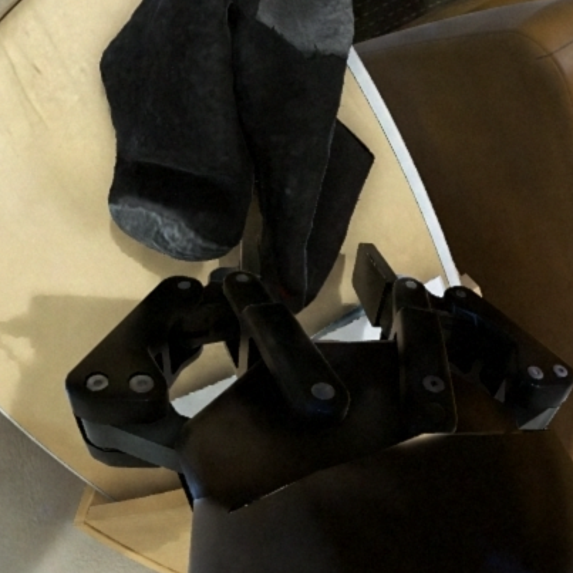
Between the point at (192, 438) and the black cloth at (232, 105), the one closer to the camera is the point at (192, 438).
Looking through the camera, the point at (37, 158) is about 153 millimeters away.
Seen from the camera, of the point at (120, 303) and the point at (4, 495) the further one is the point at (4, 495).
Of the two, the point at (154, 277) and the point at (118, 90), the one nearest the camera is the point at (118, 90).
The vector from the point at (4, 495) to the black cloth at (232, 105) has a length of 447 millimeters.
